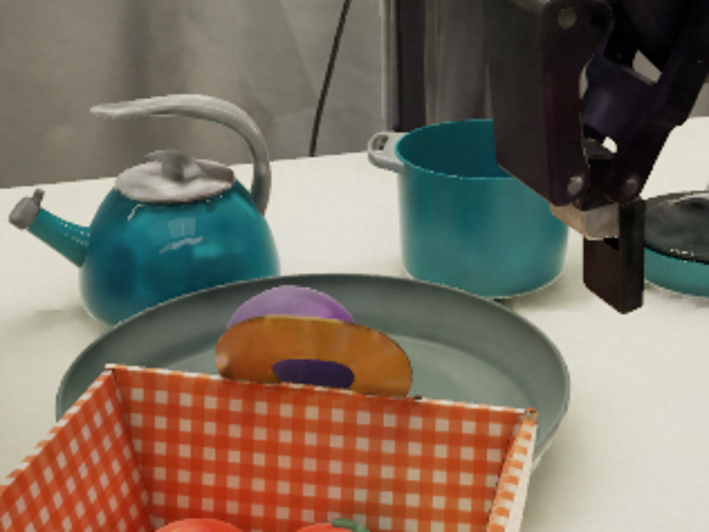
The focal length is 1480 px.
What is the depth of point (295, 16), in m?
1.59
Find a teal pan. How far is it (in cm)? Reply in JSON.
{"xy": [669, 232], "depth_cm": 92.3}
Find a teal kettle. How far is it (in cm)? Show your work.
Pixel: (169, 176)
Edges: (119, 176), (235, 176)
Span in pixels = 235 - 119 = 116 px
True span ≈ 6.8 cm
Distance = focal length · true span / span in pixels = 1480 · 6.8 / 116 = 86.8 cm
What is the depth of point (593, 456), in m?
0.73
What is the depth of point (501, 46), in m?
0.38
